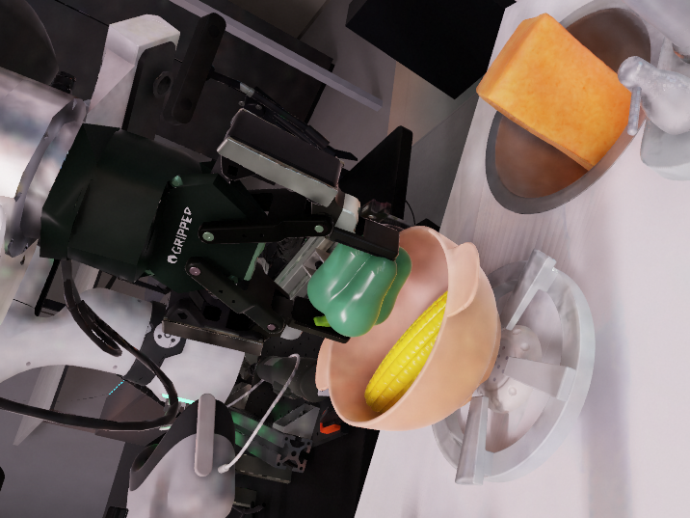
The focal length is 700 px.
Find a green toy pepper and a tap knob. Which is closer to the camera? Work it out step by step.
Green toy pepper: at (335, 289), depth: about 38.1 cm
Tap knob: at (682, 103), depth: about 33.6 cm
Depths: 33.6 < 38.1
Closer to the camera: tap knob
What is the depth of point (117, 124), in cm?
39.8
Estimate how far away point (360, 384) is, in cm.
43.4
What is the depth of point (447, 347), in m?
0.351
